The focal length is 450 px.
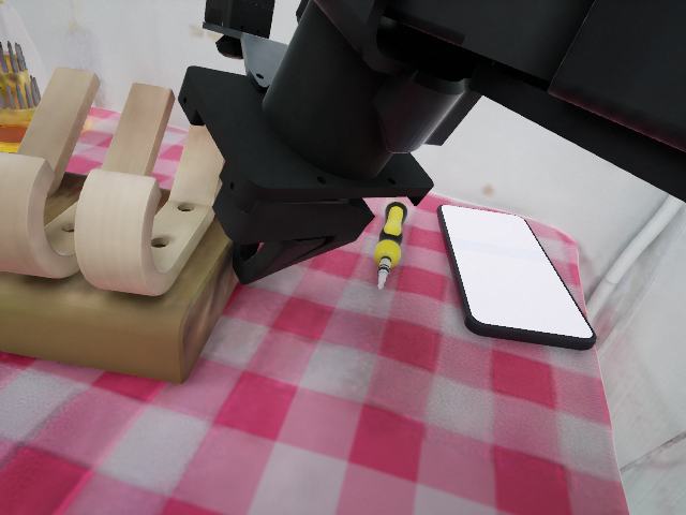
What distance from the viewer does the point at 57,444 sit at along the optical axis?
174 mm

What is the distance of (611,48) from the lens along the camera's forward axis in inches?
3.04

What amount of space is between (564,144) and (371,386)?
27.9 cm

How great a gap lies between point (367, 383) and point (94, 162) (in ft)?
1.048

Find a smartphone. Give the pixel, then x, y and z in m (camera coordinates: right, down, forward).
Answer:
[524, 287], at (0.121, 0.020, 0.301)

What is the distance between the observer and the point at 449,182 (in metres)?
0.424

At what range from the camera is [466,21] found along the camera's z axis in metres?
0.110

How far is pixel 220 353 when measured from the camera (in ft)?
0.737

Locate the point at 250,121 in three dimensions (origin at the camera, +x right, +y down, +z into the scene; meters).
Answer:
(-0.034, -0.050, 0.167)

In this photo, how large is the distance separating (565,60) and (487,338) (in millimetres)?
200

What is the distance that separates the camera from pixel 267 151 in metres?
0.161

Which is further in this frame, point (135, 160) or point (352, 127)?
point (135, 160)

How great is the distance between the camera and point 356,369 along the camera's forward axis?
0.744 ft

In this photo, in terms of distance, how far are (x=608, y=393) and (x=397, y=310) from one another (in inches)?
13.24

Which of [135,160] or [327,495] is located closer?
[327,495]

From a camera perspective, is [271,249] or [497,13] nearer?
[497,13]

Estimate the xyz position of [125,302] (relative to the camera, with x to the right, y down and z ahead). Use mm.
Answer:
(-92, 19, 192)

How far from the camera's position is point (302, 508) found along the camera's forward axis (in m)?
0.166
